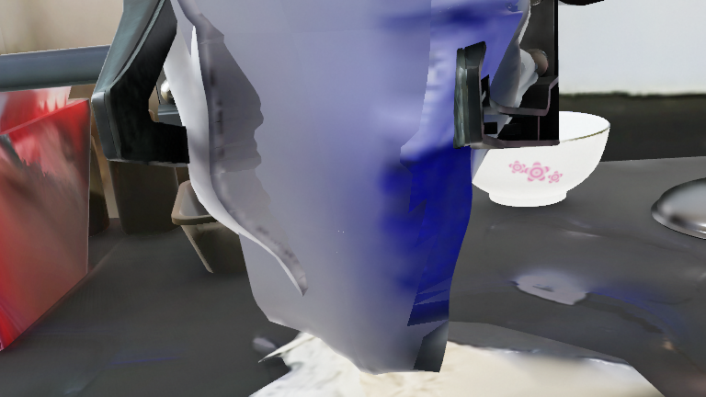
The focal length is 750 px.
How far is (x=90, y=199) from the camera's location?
74.6cm

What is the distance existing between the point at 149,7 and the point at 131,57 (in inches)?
0.83

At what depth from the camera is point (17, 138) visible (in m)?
0.513

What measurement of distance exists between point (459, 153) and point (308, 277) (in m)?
0.048

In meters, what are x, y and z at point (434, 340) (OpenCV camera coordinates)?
(0.019, 0.032, 0.170)

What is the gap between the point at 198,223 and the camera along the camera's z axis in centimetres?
58.8

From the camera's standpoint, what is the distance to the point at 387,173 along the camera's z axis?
14.9 cm

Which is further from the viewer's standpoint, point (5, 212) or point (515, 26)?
point (5, 212)

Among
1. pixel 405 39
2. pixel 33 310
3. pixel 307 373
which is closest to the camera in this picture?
pixel 405 39

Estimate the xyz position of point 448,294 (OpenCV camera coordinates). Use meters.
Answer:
(0.021, 0.021, 0.165)

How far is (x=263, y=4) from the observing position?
5.66 inches

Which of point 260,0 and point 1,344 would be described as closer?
point 260,0

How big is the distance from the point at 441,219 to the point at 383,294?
0.86 inches

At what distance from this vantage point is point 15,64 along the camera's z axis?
1.475 feet

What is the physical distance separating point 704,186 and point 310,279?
58.1cm

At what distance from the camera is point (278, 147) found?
0.163 meters

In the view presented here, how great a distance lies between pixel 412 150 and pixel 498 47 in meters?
0.025

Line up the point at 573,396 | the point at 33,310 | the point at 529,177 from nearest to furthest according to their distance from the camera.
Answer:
the point at 573,396
the point at 33,310
the point at 529,177

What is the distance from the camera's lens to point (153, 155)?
15.8 cm

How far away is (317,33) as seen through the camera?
143 mm

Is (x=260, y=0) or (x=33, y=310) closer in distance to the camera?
(x=260, y=0)

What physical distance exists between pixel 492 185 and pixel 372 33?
23.24 inches

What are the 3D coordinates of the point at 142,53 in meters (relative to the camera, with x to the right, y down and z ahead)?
(-0.044, -0.030, 0.157)
